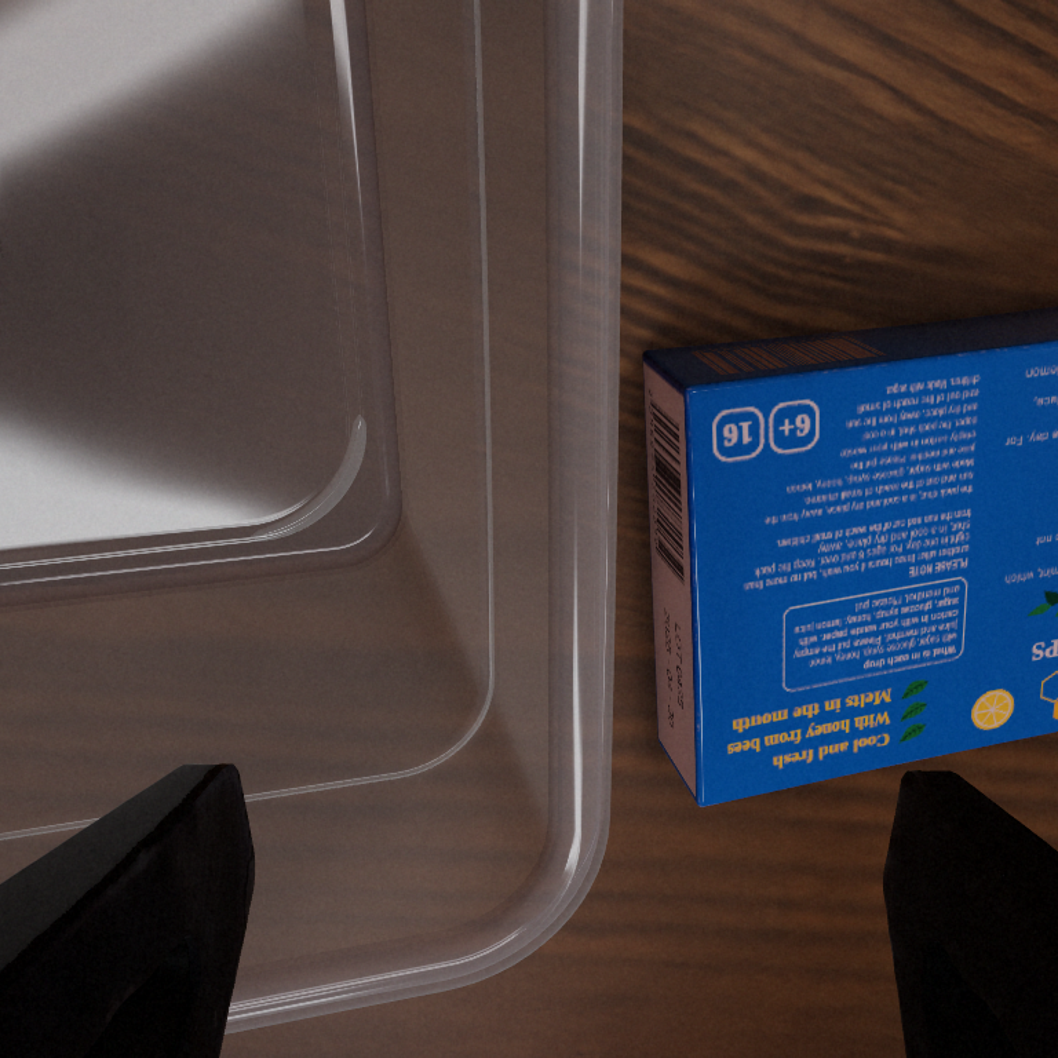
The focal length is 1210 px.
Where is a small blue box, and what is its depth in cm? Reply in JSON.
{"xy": [847, 496], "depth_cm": 21.1}
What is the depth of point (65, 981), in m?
0.074
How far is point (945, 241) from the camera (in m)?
0.226
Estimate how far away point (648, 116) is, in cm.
20.3
